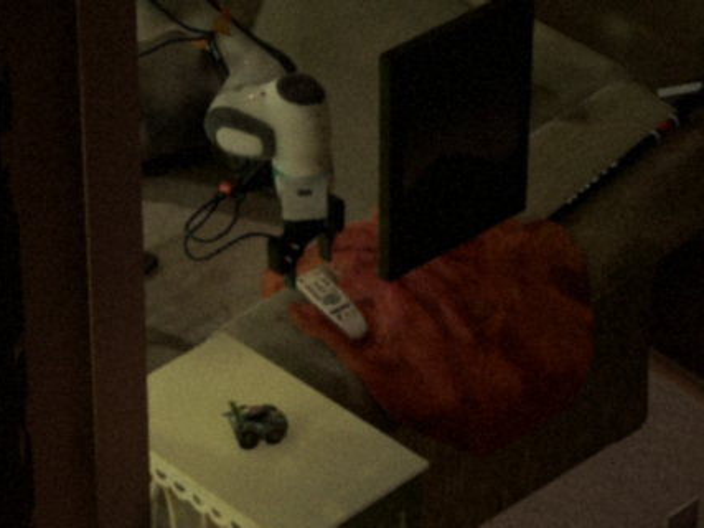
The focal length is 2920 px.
From the camera's viewpoint, the closer of the light grey remote control located at <319, 289> and the surface at <160, 38> is the light grey remote control located at <319, 289>.
Measured in 3D, the distance from the toy car located at <244, 421> to the light grey remote control located at <319, 289> is 0.42 meters.
The depth of the toy car located at <244, 421> is 4.06 meters.
The extra depth of the surface at <447, 482> over the surface at <53, 509> is 1.50 meters.
The 3D distance between the surface at <567, 212> and the surface at <241, 37> comes to 0.71 meters.
The surface at <688, 47> appears at a camera distance of 5.01 meters.
